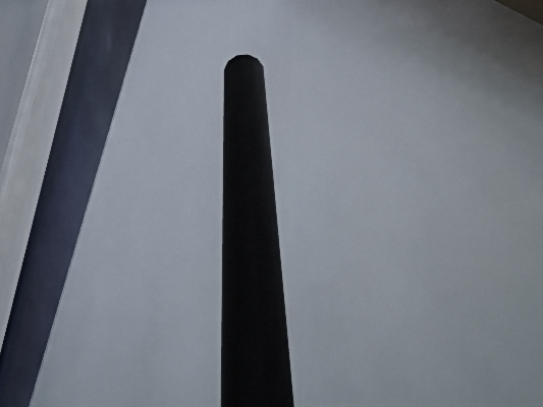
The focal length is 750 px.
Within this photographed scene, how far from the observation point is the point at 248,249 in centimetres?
12.0

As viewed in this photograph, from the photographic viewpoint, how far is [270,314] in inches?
4.26

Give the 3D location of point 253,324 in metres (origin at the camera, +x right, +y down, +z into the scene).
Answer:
(-0.003, 0.017, 0.106)

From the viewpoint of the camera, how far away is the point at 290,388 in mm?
100

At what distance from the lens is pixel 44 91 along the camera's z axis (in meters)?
0.271

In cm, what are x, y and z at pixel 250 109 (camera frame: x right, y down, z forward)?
(-0.5, -2.0, 15.8)

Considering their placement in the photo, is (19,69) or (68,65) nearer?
(19,69)

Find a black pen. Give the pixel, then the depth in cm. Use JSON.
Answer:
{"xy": [243, 182], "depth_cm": 13.5}

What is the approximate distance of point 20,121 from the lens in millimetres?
260

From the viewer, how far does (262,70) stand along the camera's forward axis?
179mm

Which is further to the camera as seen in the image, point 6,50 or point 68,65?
point 68,65

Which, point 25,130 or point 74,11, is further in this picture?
point 74,11

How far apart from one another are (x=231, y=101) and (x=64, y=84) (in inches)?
5.96

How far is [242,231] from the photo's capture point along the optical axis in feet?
0.405

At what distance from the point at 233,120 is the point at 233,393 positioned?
0.236 feet

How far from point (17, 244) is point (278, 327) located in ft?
0.557

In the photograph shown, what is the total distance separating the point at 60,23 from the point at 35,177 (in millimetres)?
63

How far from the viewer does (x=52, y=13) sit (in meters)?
0.284
